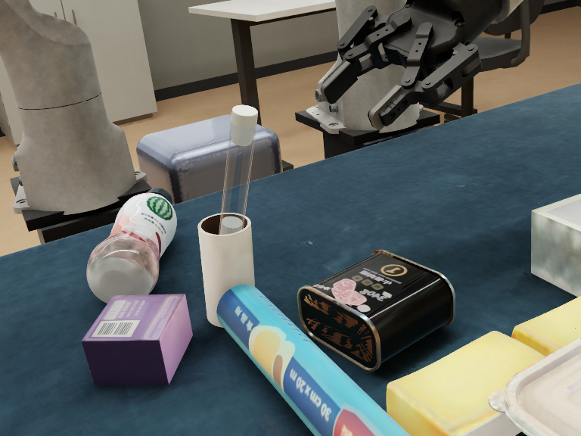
Check whether the width of the black tin can is under 8cm.
(a) Yes
(b) No
Answer: (b) No
what is distance of the purple box at column 148, row 328 to the camera
(a) 53.9cm
(b) 26.2cm
Answer: (a) 53.9cm
how far apart the purple box at column 148, row 328 and the black tin can at column 419, row 297
(a) 41.3cm
(b) 77.6cm
(c) 22.0cm
Answer: (c) 22.0cm
Estimate the clear tube's real width, not how big it looks in the image. In cm, please.
Answer: 2.0cm.
In the real world, how wide is the purple box at column 148, row 328?
(a) 4.6cm
(b) 9.8cm
(c) 1.0cm
(d) 2.2cm
Answer: (b) 9.8cm
